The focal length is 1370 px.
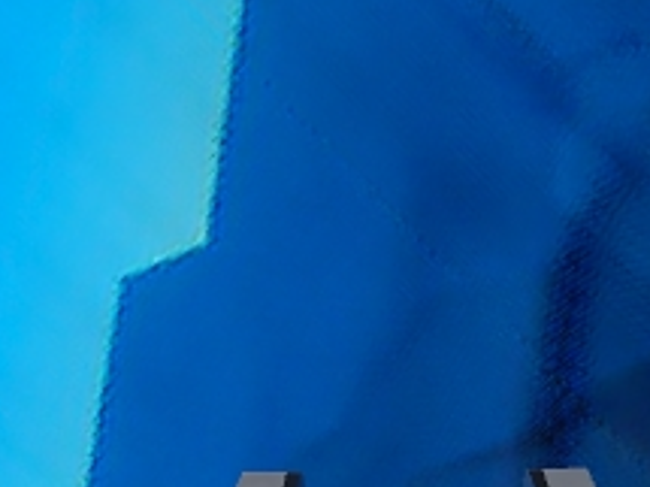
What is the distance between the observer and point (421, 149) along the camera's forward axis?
0.46 meters

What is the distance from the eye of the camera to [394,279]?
0.47 meters

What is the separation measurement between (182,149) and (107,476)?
0.12 metres

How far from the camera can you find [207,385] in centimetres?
48.1

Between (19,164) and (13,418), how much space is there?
0.297 feet

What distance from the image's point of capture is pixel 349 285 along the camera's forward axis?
18.53 inches

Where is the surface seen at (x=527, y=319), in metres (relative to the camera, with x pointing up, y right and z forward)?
(-0.026, 0.069, 0.463)

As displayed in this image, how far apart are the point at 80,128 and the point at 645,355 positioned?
0.21m

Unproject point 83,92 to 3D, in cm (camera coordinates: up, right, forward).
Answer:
(5.0, -8.1, 46.6)

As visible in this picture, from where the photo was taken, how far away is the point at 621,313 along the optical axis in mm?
464

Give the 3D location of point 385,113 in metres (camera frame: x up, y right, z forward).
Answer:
(0.043, 0.020, 0.459)

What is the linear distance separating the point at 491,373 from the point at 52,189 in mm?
163

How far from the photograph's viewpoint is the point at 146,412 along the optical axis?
1.591 ft

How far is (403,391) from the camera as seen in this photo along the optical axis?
476mm

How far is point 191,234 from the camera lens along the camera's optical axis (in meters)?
0.47

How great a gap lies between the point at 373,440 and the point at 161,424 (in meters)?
0.07

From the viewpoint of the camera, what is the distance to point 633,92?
450 millimetres
